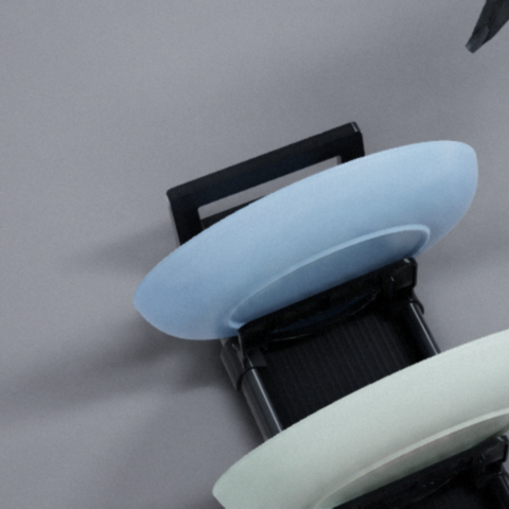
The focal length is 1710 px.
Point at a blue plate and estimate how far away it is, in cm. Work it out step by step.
Location: (383, 206)
Endpoints: (140, 313), (477, 167)
Span in the image = √((477 - 140)² + (313 - 167)²) = 367 px
True span ≈ 18.8 cm
Distance from the camera = focal length · true span / span in the image = 1710 · 18.8 / 367 = 87.6 cm
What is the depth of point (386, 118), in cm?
107.2
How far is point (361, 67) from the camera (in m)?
1.09
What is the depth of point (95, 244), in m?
1.04
